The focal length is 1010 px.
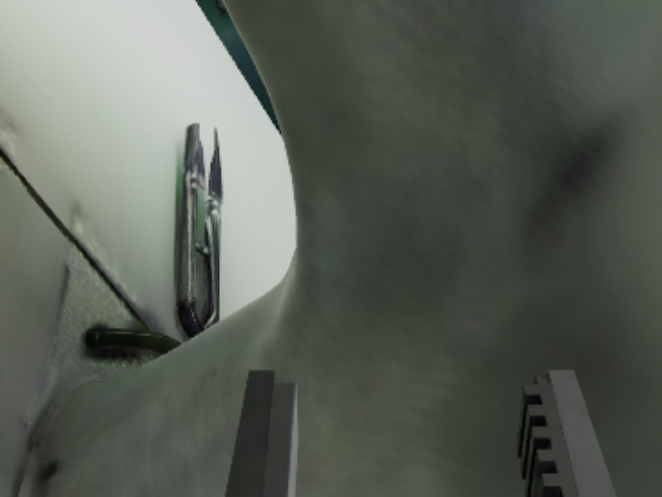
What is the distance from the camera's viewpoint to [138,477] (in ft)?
0.872

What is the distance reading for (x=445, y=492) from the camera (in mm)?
237

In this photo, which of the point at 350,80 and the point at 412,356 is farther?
the point at 412,356

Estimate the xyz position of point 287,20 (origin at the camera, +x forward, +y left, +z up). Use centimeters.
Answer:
(17.4, 0.8, 3.9)

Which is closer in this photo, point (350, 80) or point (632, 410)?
point (350, 80)

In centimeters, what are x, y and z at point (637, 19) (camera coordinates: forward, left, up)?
(16.4, -5.1, 3.8)

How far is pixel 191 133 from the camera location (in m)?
0.470

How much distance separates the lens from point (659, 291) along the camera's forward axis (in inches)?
7.64

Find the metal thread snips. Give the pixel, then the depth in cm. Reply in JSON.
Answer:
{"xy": [213, 265], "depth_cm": 44.3}

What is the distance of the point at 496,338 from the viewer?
20.6cm

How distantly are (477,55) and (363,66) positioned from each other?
2.0 cm

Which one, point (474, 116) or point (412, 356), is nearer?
point (474, 116)

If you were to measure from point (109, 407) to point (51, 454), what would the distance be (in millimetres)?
20

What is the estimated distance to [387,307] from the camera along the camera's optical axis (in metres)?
0.213

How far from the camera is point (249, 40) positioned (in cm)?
18.8

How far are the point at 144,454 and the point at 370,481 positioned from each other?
65 millimetres

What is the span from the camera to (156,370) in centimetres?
29.3

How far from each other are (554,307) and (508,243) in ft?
0.056
